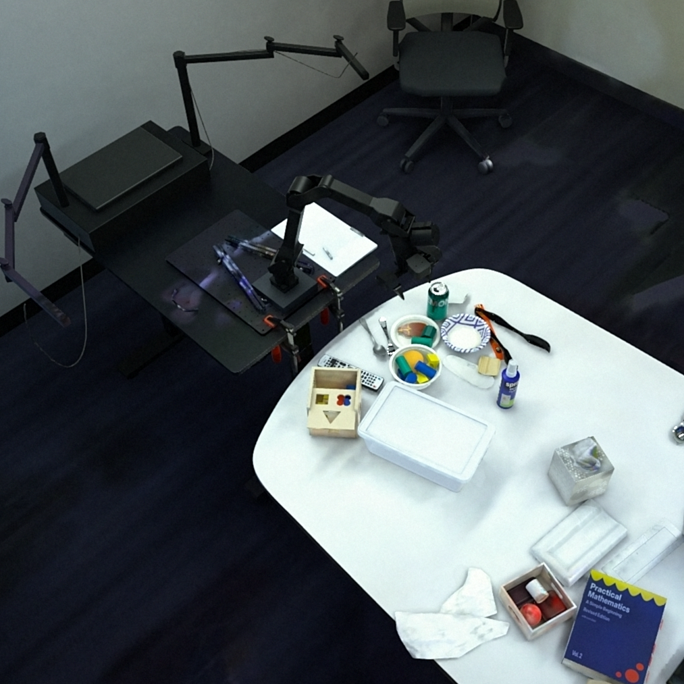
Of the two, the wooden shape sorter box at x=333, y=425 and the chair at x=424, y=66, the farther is the chair.
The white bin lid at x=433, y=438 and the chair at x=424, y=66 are 7.5ft apart.
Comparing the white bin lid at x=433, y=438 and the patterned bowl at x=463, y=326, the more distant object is the patterned bowl.
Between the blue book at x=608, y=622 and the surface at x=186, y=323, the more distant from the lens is the surface at x=186, y=323.
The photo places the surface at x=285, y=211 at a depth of 9.3ft.
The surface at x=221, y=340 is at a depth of 8.2ft.
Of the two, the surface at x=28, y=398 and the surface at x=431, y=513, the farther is the surface at x=28, y=398.
